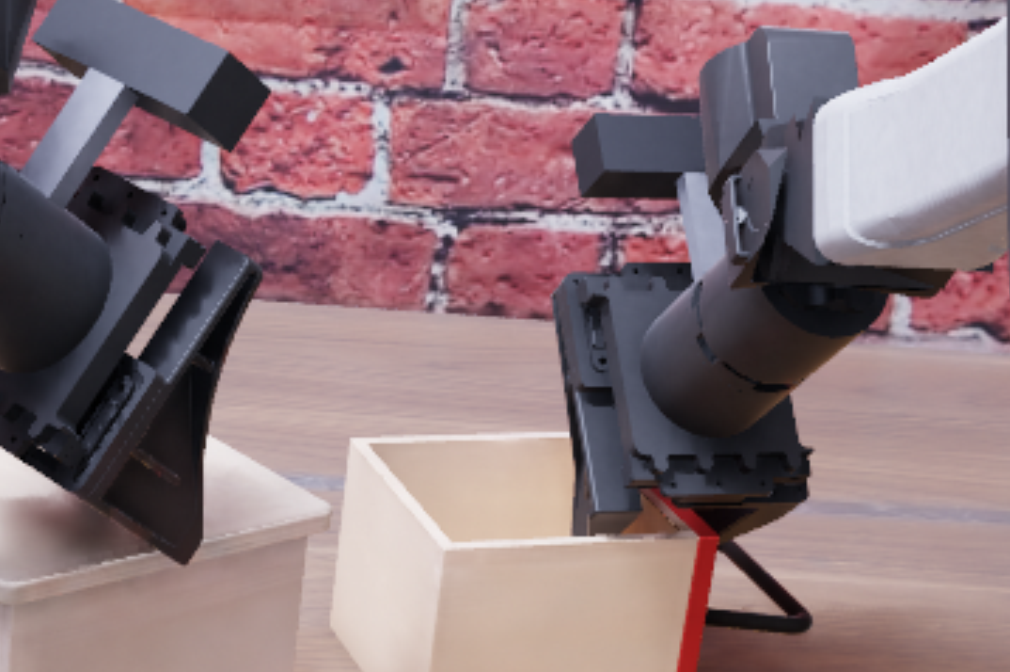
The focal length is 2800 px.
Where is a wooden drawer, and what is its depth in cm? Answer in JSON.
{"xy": [461, 566], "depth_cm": 110.4}
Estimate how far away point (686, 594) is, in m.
1.152
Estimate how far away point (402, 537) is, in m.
1.139
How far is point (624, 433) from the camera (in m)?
1.112
